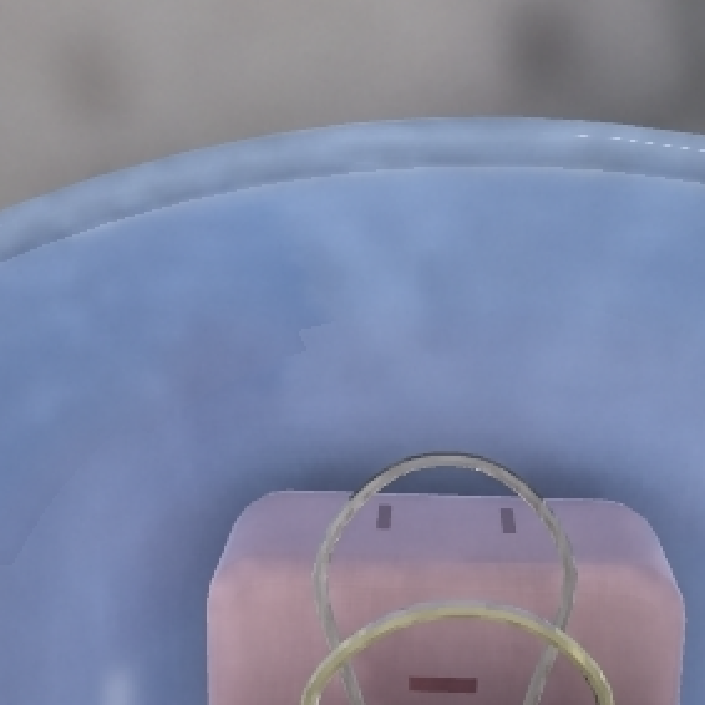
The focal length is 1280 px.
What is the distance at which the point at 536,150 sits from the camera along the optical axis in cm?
6.9

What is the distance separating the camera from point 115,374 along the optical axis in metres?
0.127

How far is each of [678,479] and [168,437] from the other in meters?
0.057

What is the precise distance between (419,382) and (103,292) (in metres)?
0.044

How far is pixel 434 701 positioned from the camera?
124mm

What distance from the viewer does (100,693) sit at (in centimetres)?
15.1

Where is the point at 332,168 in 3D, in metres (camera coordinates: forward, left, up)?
(0.069, 0.001, 0.010)

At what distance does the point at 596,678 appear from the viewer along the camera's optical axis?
78 millimetres

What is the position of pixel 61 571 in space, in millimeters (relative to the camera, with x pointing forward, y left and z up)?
(143, 32, -24)

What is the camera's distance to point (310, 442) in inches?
5.70

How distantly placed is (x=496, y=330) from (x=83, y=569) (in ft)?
0.176

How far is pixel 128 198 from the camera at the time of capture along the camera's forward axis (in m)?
0.070

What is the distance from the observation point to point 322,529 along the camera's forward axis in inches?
5.06

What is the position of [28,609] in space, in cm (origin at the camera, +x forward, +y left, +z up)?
(14.3, 3.6, -2.8)

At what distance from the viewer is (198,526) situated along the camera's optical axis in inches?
5.82

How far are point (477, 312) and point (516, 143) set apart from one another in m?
0.063

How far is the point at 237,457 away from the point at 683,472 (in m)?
0.050
